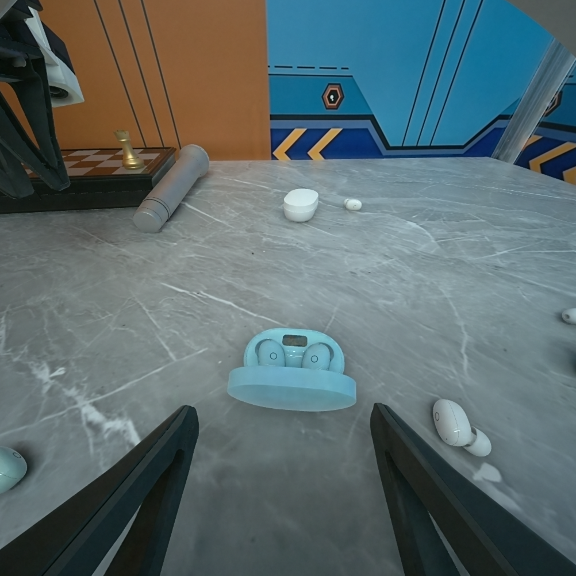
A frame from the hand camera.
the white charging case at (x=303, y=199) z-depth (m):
0.289
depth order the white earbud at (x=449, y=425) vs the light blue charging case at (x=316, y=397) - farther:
white earbud
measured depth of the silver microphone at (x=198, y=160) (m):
0.388
